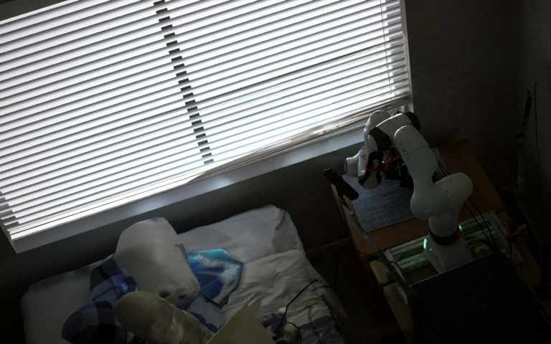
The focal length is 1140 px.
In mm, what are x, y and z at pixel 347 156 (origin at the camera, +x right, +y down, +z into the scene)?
(321, -69, 5091)

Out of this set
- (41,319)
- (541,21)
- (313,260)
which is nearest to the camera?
(541,21)

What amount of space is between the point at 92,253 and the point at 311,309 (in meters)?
1.08

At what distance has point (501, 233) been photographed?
461.9 centimetres

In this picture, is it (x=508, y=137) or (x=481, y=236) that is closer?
(x=481, y=236)

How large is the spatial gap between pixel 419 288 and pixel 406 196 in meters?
0.80

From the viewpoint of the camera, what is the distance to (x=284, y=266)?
15.713 ft

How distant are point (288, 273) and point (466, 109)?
3.638ft

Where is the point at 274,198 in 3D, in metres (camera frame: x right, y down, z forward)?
(-0.005, 0.118, 5.164)

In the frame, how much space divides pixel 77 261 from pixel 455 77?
1.85 m

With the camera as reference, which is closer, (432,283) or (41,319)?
(432,283)

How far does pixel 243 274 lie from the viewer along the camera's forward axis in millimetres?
4794

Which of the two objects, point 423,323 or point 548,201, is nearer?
point 423,323

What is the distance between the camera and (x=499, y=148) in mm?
5369

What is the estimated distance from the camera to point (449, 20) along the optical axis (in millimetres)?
4624

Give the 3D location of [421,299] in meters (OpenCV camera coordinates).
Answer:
(0.537, 0.471, 4.197)

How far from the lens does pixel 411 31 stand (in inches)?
181.55

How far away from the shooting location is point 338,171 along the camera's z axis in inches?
202.85

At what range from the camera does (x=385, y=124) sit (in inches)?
174.45

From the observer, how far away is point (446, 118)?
5.09 metres

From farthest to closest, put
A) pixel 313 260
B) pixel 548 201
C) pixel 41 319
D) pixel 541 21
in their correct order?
1. pixel 313 260
2. pixel 548 201
3. pixel 41 319
4. pixel 541 21

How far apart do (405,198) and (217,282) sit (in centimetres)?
90.0

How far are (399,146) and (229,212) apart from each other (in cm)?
107.8
